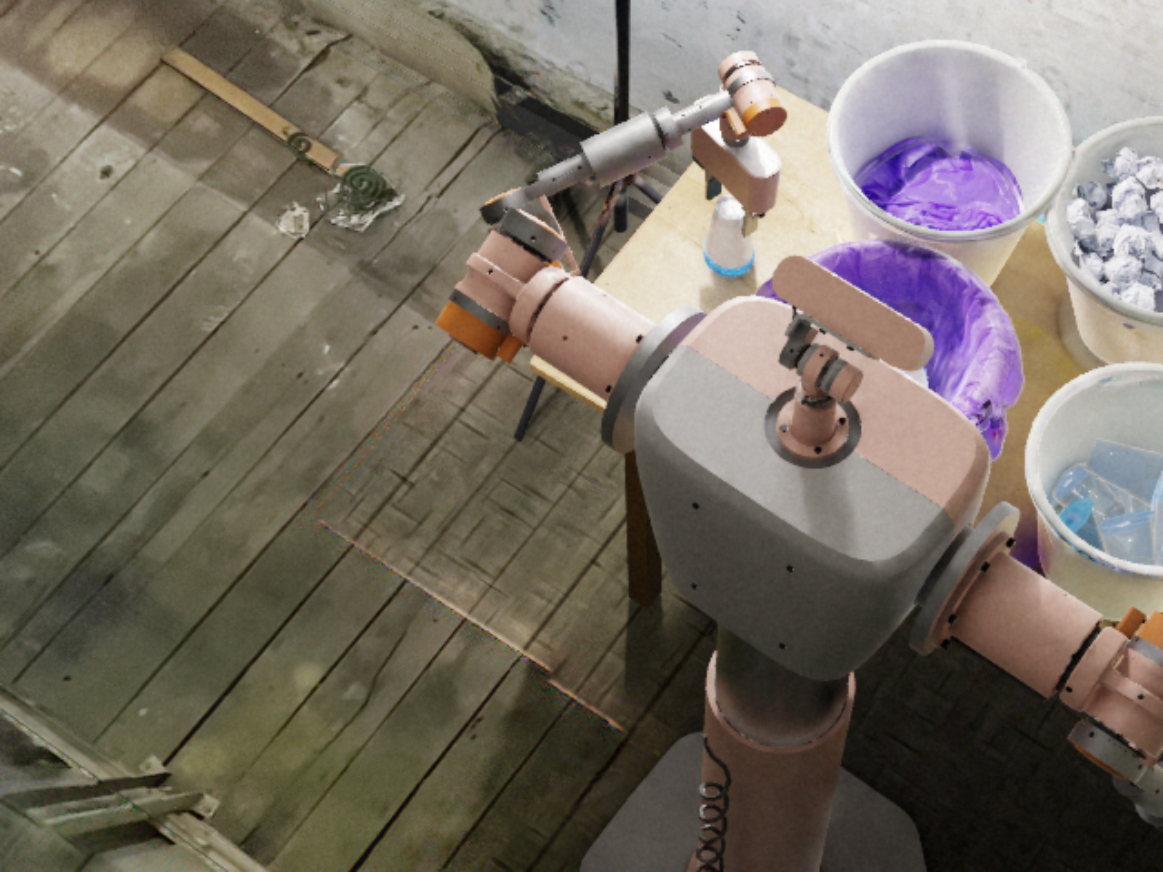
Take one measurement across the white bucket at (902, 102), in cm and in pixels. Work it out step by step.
Real size ≈ 30.5 cm
Edge pixels: (830, 114), (1061, 190)
Size in the image = √((1061 - 830)² + (190 - 114)²) = 243 px
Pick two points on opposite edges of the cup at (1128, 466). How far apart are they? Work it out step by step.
Real size ≈ 5.6 cm
Edge pixels: (1116, 488), (1139, 448)
Size in the image = √((1139 - 1116)² + (488 - 448)²) = 46 px
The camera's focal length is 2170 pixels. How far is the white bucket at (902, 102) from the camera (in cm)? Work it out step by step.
Depth = focal length × real size / size in the image = 2170 × 30.5 / 243 = 272.4 cm
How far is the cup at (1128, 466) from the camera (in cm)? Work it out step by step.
Depth = focal length × real size / size in the image = 2170 × 5.6 / 46 = 264.2 cm
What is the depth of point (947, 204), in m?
2.85
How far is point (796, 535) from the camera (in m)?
2.00
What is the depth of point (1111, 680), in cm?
198.5
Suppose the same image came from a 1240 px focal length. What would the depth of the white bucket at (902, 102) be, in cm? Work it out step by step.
Depth = focal length × real size / size in the image = 1240 × 30.5 / 243 = 155.6 cm
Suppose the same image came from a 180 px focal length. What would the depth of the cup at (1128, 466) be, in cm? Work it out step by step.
Depth = focal length × real size / size in the image = 180 × 5.6 / 46 = 21.9 cm
